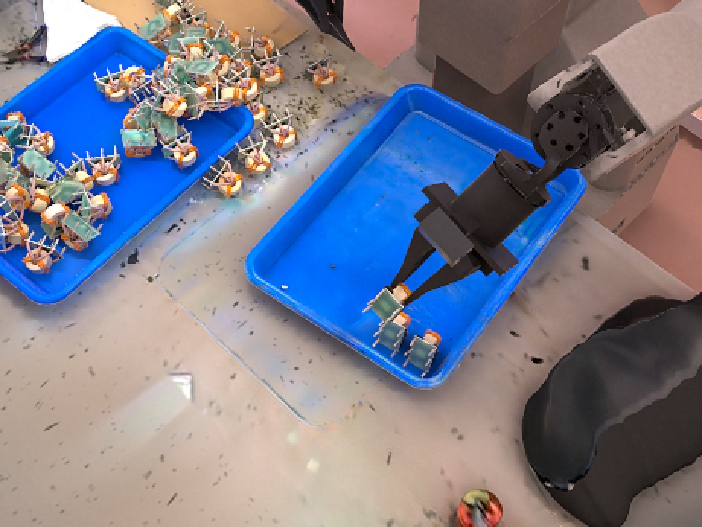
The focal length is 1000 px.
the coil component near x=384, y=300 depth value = 91.4 centimetres
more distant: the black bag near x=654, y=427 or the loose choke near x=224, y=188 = the loose choke
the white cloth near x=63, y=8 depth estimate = 126.5 centimetres
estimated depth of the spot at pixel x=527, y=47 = 144.4 centimetres
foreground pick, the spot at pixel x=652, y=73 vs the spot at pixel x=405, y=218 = the spot at pixel x=652, y=73
